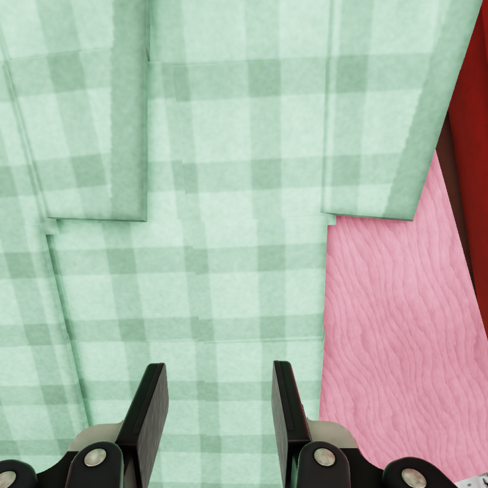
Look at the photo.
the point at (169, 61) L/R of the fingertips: Left
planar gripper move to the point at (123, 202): Left: 5 centimeters, up: 6 centimeters
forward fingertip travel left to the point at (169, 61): 6 centimeters
